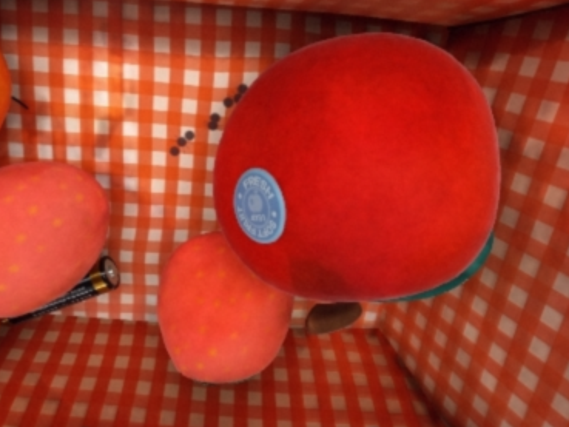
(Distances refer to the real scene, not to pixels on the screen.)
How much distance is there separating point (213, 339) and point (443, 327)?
8.4 centimetres

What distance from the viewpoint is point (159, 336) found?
18.5 cm

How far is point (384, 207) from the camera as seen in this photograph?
0.102 meters

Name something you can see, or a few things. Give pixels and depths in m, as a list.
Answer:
- red toy strawberry (30, 244): 0.123 m
- red toy fruit (369, 127): 0.103 m

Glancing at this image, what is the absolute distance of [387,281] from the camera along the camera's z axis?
0.113 m

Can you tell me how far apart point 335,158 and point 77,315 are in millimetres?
141

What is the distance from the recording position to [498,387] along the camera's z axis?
15.4 cm

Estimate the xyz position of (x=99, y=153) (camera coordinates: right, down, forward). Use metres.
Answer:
(-0.070, -0.023, 0.159)

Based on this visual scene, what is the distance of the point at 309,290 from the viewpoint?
12.4 centimetres

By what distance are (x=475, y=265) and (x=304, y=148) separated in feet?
0.194

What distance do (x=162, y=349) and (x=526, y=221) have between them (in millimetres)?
136

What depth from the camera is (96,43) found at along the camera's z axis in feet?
0.481

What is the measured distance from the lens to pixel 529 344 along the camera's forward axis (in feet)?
0.468

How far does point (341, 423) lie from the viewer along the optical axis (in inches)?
6.67

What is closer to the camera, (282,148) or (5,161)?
(282,148)

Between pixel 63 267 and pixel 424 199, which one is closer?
pixel 424 199

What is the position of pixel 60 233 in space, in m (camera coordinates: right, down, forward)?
(-0.069, 0.006, 0.128)

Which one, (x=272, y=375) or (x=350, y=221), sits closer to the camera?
(x=350, y=221)
